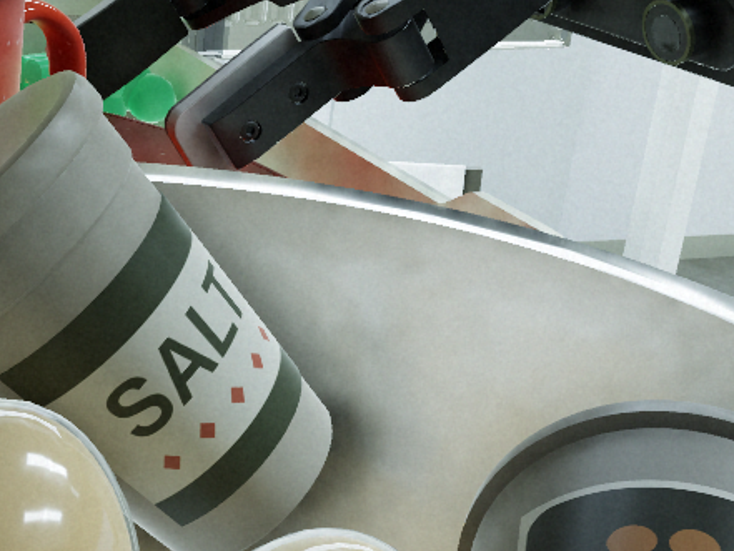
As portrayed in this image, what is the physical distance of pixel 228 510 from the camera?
0.18 metres

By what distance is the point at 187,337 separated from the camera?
0.17m

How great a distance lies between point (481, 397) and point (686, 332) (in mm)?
34

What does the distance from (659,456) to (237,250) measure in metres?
0.09

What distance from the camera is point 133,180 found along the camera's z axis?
16.9 centimetres

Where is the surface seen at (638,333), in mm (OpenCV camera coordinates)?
(38, 8, 189)

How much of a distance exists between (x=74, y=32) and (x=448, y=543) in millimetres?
197

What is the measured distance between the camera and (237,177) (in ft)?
0.69

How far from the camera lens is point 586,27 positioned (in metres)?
0.44

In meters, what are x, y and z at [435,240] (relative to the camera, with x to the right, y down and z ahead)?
(0.010, -0.005, 0.203)

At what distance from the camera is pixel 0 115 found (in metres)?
0.18

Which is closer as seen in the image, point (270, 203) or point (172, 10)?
point (270, 203)

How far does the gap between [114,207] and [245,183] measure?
0.151 ft

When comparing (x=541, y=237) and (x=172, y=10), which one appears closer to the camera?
(x=541, y=237)

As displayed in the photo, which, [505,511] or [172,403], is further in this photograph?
[172,403]

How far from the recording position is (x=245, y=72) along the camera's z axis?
308mm

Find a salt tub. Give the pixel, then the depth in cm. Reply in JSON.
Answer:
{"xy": [50, 278], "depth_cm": 15.8}

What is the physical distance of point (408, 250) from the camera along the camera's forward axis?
0.20m
